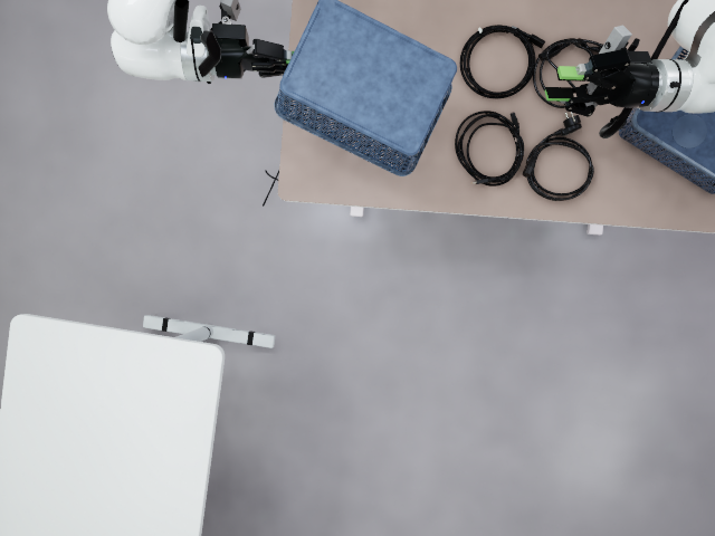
How far into the scene is the point at [570, 482], counting from the camera? -> Approximately 2.14 m
Judging by depth only, is the black coiled cable at pixel [521, 147] nearer to the viewer than the blue plastic basket at pixel [343, 49]? -> No
I want to know how far the point at [388, 189] is from the camera. -> Approximately 1.27 m
How far away from the viewer does the point at [713, 72] sit? -> Approximately 0.86 m
